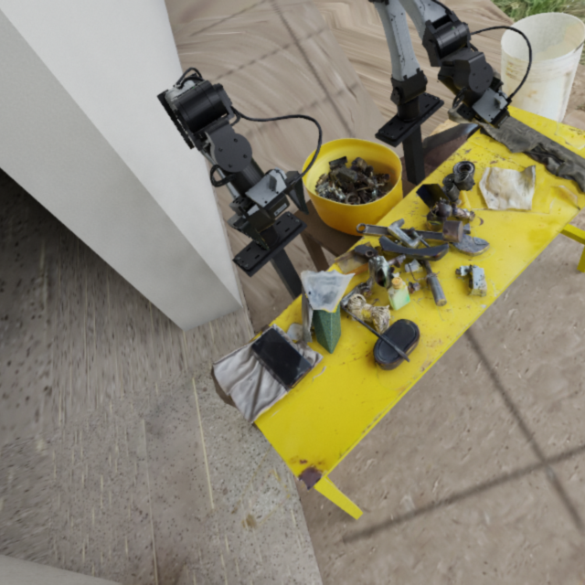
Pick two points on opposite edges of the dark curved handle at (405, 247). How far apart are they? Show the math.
Actual span ≈ 15.6 cm
Endpoints: (380, 245), (447, 252)
Span in pixels = √((447 - 380)² + (252 - 245)²) = 67 px
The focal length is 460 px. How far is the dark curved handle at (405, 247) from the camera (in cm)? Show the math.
Distance from the camera = focal length · actual span / span in pixels = 460 · 15.6 / 67 = 107.1 cm
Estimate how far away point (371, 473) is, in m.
1.381
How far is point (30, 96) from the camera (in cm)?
99.9
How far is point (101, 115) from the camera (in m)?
1.162
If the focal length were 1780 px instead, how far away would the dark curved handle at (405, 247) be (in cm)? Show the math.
Distance from the camera = focal length · actual span / span in pixels = 1780 · 15.6 / 67 = 414.4 cm
